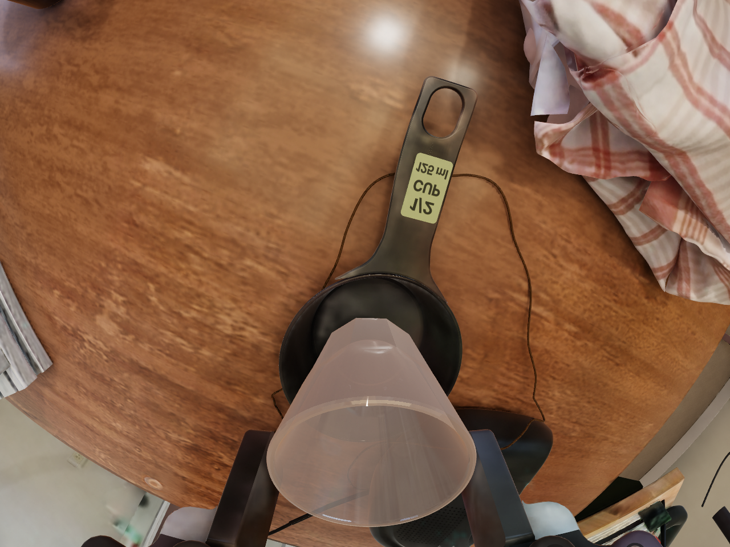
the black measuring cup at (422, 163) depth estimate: 12.0 centimetres
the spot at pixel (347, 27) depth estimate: 13.5 centimetres
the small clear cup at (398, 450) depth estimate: 10.8 centimetres
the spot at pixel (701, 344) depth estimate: 19.8 centimetres
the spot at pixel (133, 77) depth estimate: 13.8 centimetres
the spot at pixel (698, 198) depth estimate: 9.4 centimetres
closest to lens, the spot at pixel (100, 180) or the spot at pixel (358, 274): The spot at pixel (358, 274)
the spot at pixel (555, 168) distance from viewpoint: 15.7 centimetres
